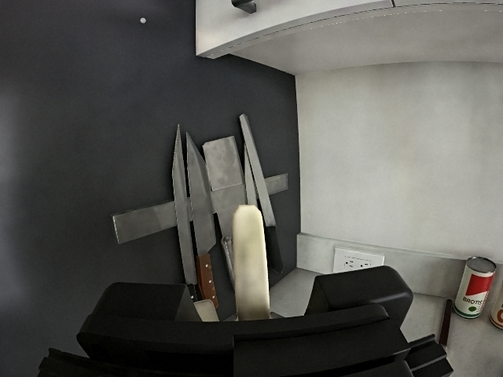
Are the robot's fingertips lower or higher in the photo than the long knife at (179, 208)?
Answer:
lower
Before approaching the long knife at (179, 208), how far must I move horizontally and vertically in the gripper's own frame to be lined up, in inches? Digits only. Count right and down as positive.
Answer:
(-4, 1)
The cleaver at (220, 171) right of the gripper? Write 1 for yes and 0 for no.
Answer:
0
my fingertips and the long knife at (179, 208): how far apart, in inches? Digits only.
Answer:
10
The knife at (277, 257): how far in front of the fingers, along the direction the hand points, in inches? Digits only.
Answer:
15
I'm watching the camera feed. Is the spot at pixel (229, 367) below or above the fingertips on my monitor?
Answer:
below
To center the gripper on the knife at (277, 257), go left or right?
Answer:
right
